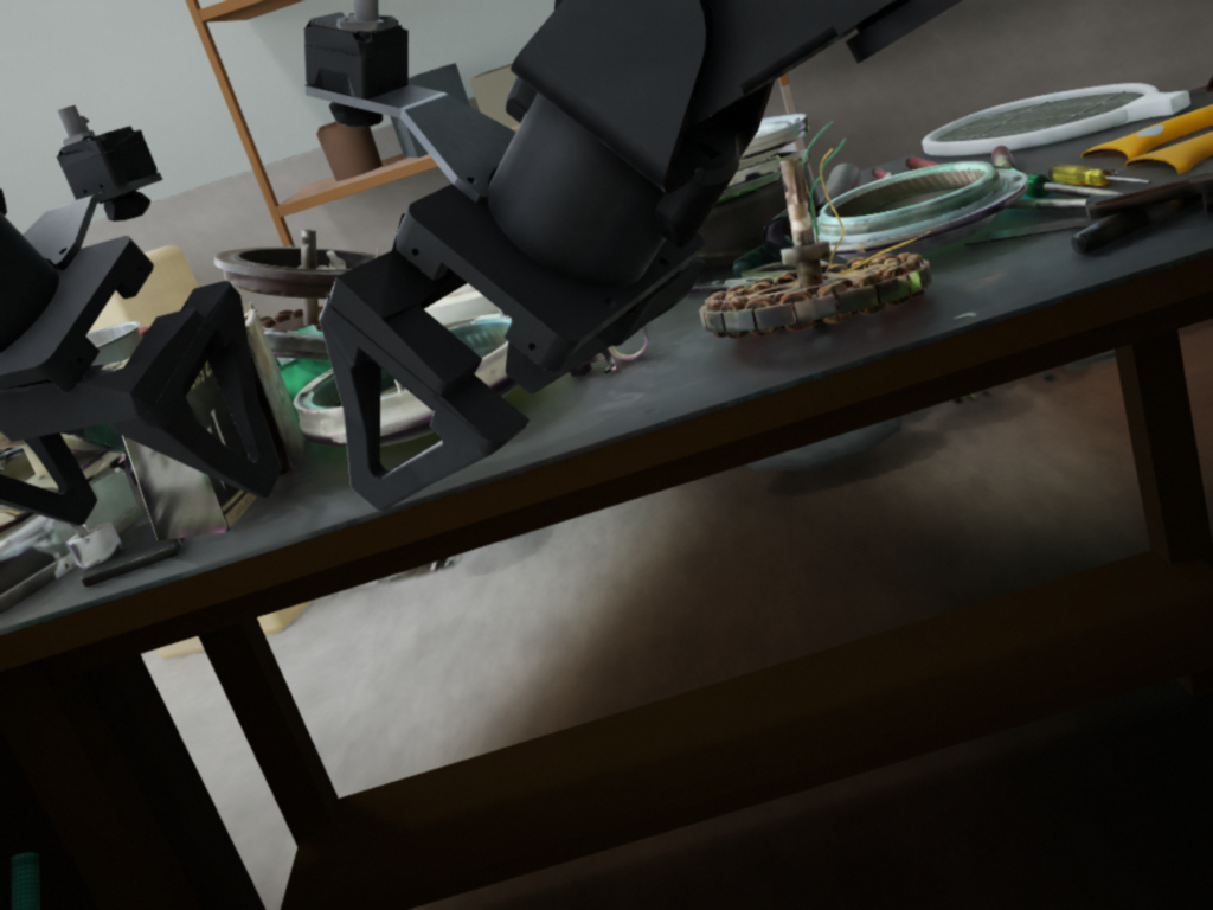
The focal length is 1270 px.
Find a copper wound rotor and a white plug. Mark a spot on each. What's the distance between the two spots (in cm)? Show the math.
Copper wound rotor: at (764, 301), depth ~ 87.7 cm
White plug: at (106, 540), depth ~ 92.9 cm
Difference in the image plane ~ 50.4 cm
Depth difference = 92.9 - 87.7 = 5.2 cm
Distance = sqrt(difference in the image plane**2 + depth difference**2) = sqrt(50.4**2 + 5.2**2) = 50.7 cm
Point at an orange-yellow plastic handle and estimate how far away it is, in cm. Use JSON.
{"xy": [1131, 148], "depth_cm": 112.9}
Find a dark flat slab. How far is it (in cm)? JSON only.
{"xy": [135, 545], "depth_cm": 94.0}
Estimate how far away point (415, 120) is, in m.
0.40
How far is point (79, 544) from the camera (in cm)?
91.9
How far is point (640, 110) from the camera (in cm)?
33.8
